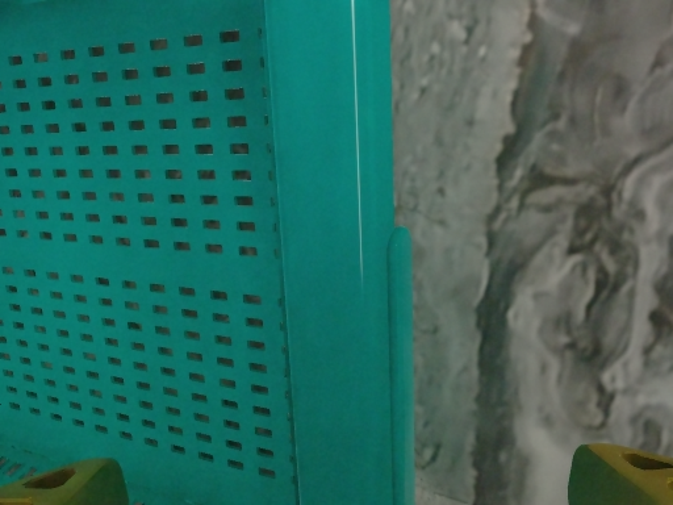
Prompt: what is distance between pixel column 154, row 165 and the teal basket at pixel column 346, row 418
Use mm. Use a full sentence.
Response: As the crow flies, pixel column 154, row 165 to the teal basket at pixel column 346, row 418 is 161mm.

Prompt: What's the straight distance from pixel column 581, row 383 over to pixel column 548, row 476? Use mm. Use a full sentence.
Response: The distance of pixel column 581, row 383 from pixel column 548, row 476 is about 35mm.

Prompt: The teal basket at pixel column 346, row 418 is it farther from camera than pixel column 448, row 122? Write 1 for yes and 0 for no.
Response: 0

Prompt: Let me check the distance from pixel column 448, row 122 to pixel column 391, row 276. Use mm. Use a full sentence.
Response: The straight-line distance between pixel column 448, row 122 and pixel column 391, row 276 is 105mm.

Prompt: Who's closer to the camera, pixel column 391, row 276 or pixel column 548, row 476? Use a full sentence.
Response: Looking at pixel column 391, row 276 and pixel column 548, row 476, the camera sits closer to pixel column 391, row 276.

